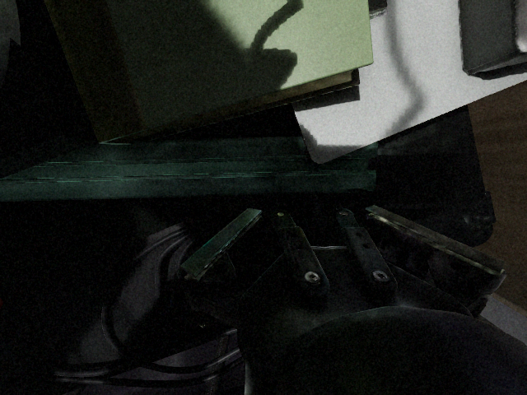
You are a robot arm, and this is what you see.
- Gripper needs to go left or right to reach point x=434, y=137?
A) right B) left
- A
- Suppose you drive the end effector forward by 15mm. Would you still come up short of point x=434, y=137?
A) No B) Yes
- B
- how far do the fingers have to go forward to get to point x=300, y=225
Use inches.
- 0.3in.
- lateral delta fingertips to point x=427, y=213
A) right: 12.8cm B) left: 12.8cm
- A
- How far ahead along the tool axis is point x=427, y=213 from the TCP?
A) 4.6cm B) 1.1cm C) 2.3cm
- B
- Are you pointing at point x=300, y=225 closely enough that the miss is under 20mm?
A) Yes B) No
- B
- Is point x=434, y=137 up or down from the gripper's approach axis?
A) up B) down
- A
